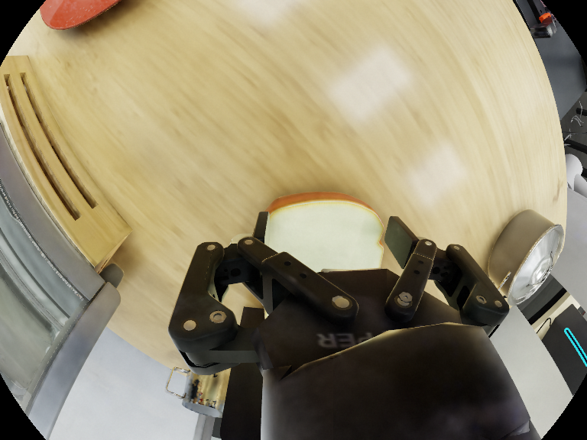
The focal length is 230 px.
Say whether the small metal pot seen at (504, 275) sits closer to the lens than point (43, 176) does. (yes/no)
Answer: No.
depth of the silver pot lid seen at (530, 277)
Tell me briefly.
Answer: Maybe 0.160 m.
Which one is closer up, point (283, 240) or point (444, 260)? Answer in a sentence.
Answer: Point (444, 260) is closer.
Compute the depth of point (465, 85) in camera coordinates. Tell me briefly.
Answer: Around 0.133 m.
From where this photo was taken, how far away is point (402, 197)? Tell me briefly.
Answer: Estimated at 0.181 m.
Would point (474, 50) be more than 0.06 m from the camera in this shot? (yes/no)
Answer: Yes.
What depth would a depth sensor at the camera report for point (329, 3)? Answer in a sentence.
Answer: The camera is 0.112 m from point (329, 3).
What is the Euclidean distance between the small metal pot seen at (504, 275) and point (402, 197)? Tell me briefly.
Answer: Just about 0.175 m.
